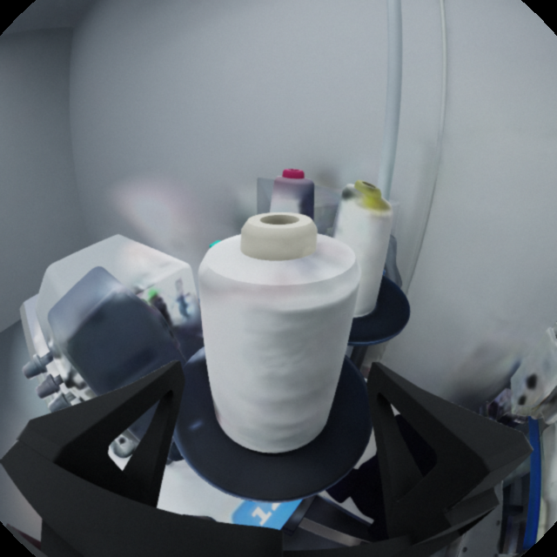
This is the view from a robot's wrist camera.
Q: Can you tell if the spot at 266,294 is closer to the camera than the spot at 179,399?
A: Yes
Q: Can you tell if the spot at 250,466 is closer to the camera than the large white thread cone at 271,339?
A: No
Q: Can you tell if the spot at 303,191 is closer to the camera than the spot at 328,313?
A: No
Q: Can you tell if the spot at 313,388 is closer to the camera than the spot at 230,282?
A: No
Q: In three-dimensional space, how far apart are the spot at 179,399 and the large white thread cone at 271,339, in metres?
A: 0.064
Q: How far is the spot at 230,282 to the spot at 313,388, in metres?
A: 0.055
Q: Tell me the distance between the spot at 303,191 and the spot at 250,466. In metres, please.
A: 0.297
